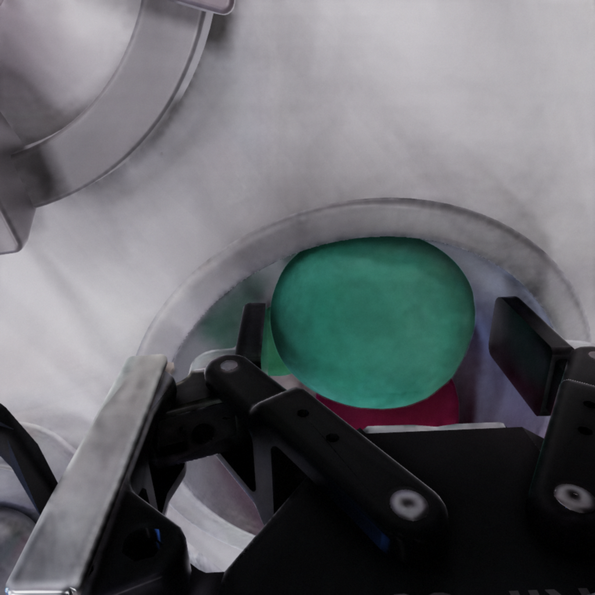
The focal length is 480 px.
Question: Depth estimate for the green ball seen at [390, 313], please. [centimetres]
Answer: 13.5 centimetres

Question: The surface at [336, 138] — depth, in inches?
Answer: 5.0 inches

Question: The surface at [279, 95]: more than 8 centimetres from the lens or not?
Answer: yes

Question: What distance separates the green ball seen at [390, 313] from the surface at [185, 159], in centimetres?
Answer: 7.0 centimetres

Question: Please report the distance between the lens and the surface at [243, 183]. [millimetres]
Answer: 132 millimetres

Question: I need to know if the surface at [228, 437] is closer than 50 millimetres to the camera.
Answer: no

